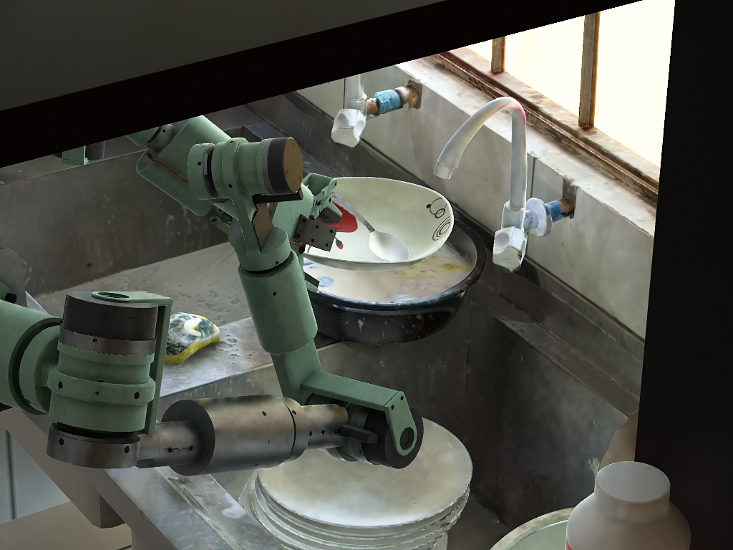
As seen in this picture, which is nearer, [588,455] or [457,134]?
[457,134]

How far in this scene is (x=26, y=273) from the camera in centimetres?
352.4

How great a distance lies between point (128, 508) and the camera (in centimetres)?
275.7

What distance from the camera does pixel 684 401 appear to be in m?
1.913

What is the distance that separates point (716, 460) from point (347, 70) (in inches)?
23.78

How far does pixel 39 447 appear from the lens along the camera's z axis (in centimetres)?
322.9

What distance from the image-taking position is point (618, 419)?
9.673 feet

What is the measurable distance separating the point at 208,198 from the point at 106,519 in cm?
86.7

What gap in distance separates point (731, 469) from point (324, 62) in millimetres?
619

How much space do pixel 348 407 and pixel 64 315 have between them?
40.3 cm

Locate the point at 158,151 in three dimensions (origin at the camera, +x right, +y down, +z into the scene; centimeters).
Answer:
(-23.7, -14.1, 271.4)

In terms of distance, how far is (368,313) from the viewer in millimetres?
3024

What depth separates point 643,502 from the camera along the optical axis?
187.9cm

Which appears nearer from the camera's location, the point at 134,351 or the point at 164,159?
the point at 134,351

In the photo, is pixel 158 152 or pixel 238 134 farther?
pixel 238 134

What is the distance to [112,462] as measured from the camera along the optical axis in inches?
84.78

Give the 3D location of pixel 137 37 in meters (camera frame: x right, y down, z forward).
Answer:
(-0.135, -0.140, 1.404)
